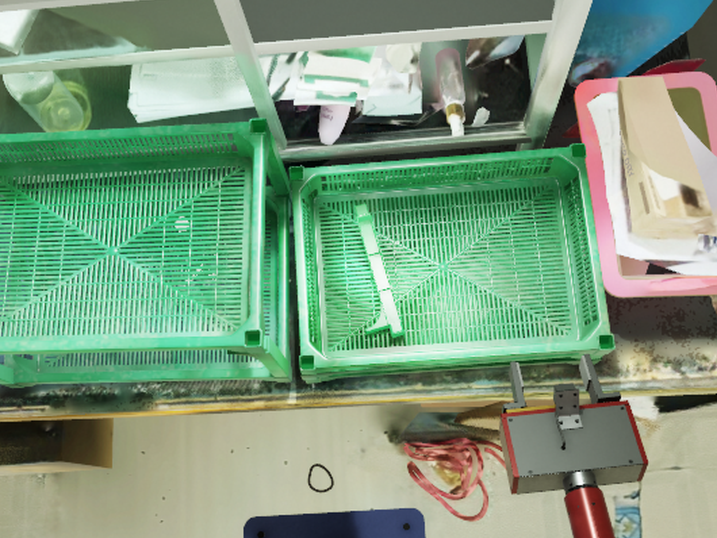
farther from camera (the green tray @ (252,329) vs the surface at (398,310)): the surface at (398,310)
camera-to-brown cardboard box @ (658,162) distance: 107.0 cm
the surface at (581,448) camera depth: 94.2 cm
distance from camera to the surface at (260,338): 100.0 cm
